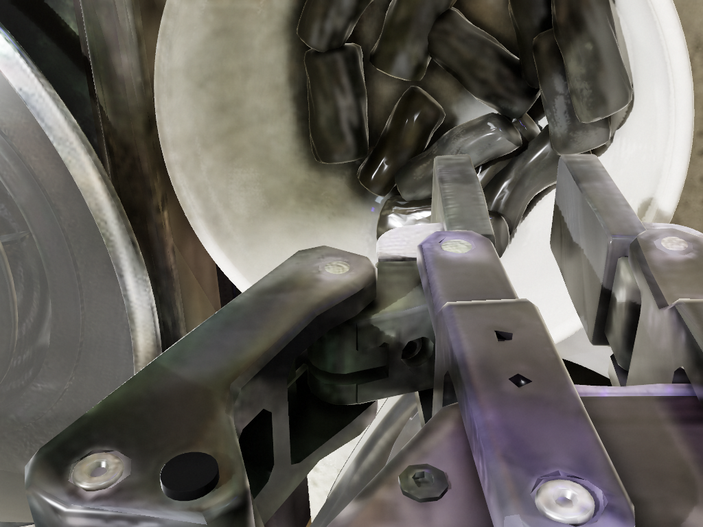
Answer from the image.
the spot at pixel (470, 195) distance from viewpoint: 149 millimetres.
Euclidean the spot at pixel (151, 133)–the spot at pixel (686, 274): 215 millimetres.
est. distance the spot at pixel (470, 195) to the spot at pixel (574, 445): 73 millimetres.
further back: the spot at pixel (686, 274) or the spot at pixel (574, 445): The spot at pixel (686, 274).
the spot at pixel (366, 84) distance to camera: 316 millimetres.
